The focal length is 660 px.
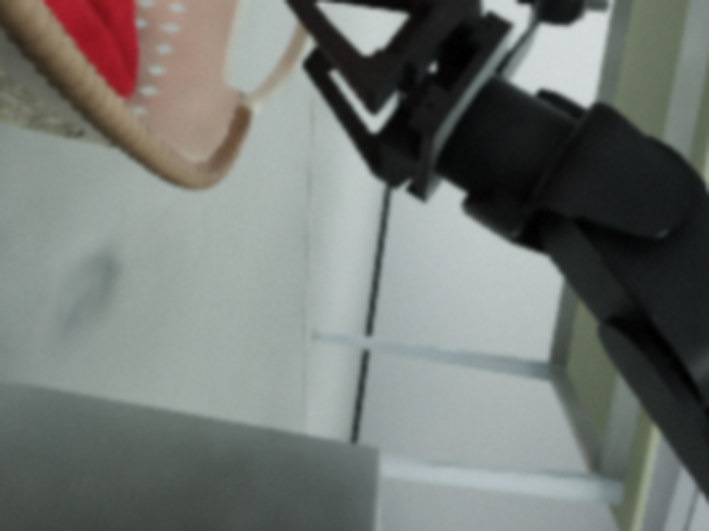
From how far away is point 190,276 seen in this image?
0.768 m

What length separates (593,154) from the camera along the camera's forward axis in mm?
273

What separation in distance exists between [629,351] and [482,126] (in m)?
0.113

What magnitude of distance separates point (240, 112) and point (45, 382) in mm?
287

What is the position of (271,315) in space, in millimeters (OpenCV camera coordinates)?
(-160, 86, 1306)

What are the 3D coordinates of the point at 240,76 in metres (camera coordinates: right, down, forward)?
(-0.144, -0.242, 0.814)

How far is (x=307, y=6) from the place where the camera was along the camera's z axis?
0.294 meters

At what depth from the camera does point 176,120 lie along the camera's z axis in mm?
304

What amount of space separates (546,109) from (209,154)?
152 millimetres

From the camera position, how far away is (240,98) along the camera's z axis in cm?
31.7

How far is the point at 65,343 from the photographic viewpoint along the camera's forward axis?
50.6cm

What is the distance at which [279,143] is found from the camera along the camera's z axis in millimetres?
1108

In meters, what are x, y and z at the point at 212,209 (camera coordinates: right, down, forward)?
(-0.171, -0.072, 0.804)

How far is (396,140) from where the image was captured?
0.992 ft

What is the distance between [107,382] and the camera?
0.596 metres
